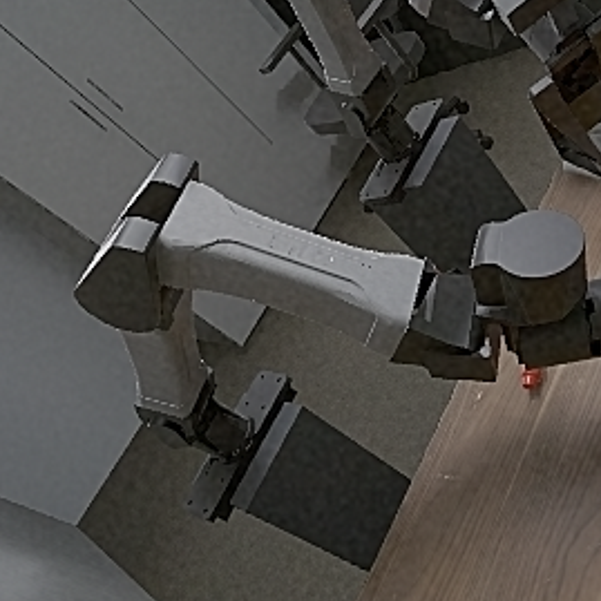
Is the camera closer to point column 439, row 472 than to point column 168, row 439?
Yes
How far away does point column 579, row 291 sit from the point where this was shot?
Around 39.0 centimeters
depth of point column 378, row 336
Around 46.5 centimeters
